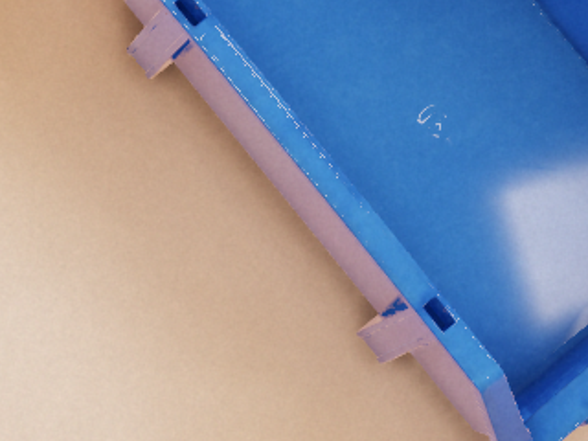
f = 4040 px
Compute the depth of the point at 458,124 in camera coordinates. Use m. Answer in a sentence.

The camera is separated from the point at 458,124 by 1.53 m.

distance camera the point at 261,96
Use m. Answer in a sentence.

From the look of it, the point at 261,96 is 1.40 m from the camera.

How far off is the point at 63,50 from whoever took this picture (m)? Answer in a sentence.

The point at 63,50 lies at roughly 1.51 m from the camera.

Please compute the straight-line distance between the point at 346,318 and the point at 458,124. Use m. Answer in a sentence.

The 3D distance between the point at 346,318 and the point at 458,124 comes to 0.09 m.

